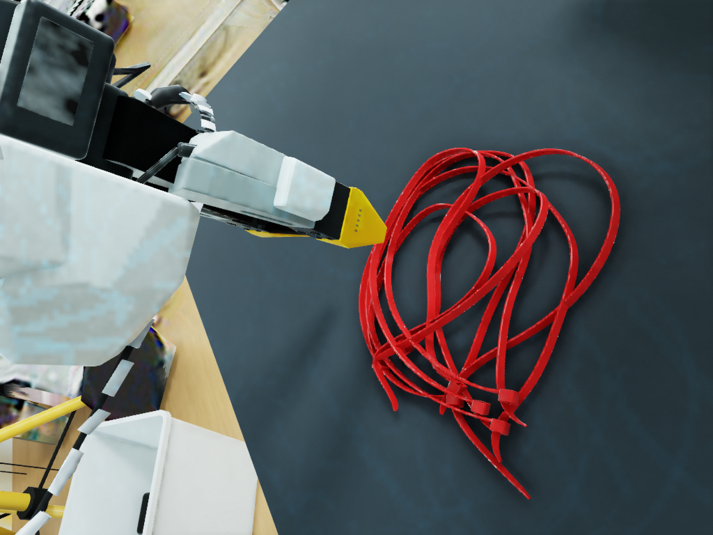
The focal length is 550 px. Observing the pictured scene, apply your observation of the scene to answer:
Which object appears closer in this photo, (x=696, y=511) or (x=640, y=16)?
(x=696, y=511)

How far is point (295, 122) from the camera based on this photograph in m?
0.487

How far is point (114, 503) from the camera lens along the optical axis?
127.7 cm

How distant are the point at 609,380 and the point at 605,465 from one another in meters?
0.037

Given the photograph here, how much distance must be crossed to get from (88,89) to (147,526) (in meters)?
1.052

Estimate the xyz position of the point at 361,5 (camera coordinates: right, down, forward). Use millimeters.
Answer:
(5, -238, 502)

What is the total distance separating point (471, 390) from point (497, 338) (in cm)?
3.0

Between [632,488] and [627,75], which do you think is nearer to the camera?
[632,488]

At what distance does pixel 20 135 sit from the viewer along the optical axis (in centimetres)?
16.4

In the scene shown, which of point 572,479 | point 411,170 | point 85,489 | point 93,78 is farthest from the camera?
point 85,489

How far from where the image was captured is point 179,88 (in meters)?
0.292

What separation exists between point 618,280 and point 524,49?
0.179 m

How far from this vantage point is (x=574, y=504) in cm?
23.9

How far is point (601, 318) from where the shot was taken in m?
0.264

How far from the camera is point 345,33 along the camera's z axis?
499 mm

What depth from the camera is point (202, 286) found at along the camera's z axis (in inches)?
18.40

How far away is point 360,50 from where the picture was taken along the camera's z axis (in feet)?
1.555

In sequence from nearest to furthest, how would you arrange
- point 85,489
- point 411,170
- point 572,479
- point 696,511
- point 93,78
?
point 93,78
point 696,511
point 572,479
point 411,170
point 85,489

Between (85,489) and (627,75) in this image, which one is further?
(85,489)

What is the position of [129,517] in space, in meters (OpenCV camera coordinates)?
(-0.530, 0.584, 1.295)

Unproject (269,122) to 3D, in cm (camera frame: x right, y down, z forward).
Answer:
(-8.1, -13.5, 51.3)

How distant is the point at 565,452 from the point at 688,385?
0.059 meters

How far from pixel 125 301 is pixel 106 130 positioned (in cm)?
5.9
